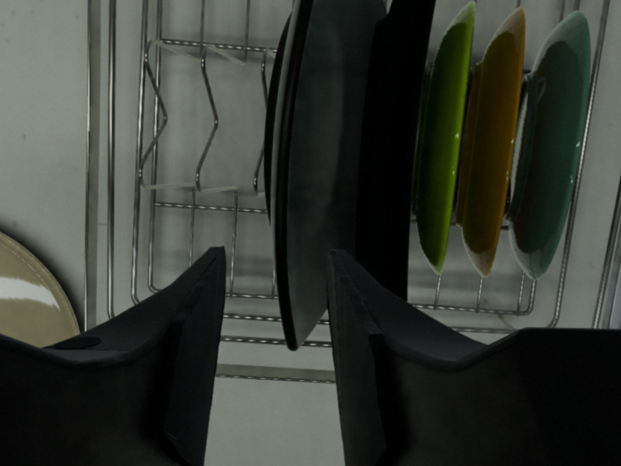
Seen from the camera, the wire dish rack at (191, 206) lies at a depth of 32.5cm.
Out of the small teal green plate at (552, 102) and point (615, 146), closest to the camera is the small teal green plate at (552, 102).
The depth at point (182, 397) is 9.0cm.
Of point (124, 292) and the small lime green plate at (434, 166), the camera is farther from point (124, 292).
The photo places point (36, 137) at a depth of 33.6cm.
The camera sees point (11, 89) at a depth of 32.9cm.
